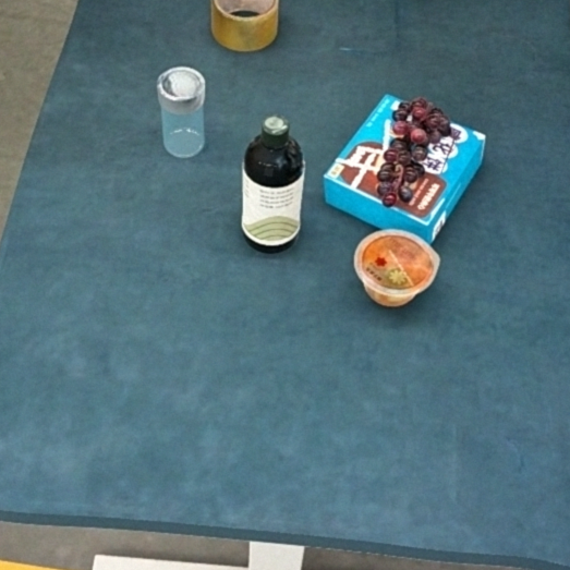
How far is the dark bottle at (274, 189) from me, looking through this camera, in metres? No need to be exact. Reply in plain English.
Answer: The camera sees the dark bottle at (274, 189) at a depth of 1.1 m.
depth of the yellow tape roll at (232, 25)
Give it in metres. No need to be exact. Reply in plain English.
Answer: From where the picture was taken, the yellow tape roll at (232, 25) is about 1.4 m away.
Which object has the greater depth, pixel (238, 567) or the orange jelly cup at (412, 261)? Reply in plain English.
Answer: Out of pixel (238, 567) and the orange jelly cup at (412, 261), the one further from the camera is pixel (238, 567).
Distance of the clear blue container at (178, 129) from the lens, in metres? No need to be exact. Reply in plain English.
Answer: The camera's distance to the clear blue container at (178, 129) comes out to 1.2 m.
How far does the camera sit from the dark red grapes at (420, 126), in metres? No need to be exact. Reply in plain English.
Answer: Looking through the camera, the dark red grapes at (420, 126) are about 1.2 m away.
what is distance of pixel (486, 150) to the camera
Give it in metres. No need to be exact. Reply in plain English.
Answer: Pixel (486, 150) appears at a camera distance of 1.3 m.
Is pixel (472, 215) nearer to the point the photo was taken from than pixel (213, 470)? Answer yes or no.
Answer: no
